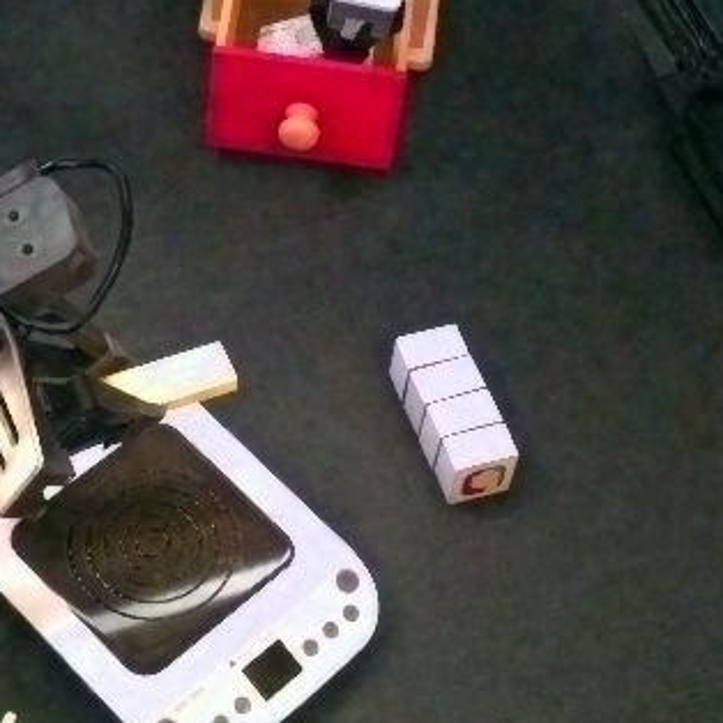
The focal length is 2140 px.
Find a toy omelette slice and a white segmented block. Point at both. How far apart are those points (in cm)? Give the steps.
Toy omelette slice: at (171, 390), depth ≈ 108.4 cm
White segmented block: at (443, 385), depth ≈ 118.9 cm
Difference in the image plane ≈ 14.5 cm
Depth difference = 118.9 − 108.4 = 10.5 cm
Distance = √(difference in the image plane² + depth difference²) = √(14.5² + 10.5²) = 17.9 cm
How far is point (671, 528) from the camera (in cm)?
119.0
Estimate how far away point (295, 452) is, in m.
1.20
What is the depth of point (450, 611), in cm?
114.8
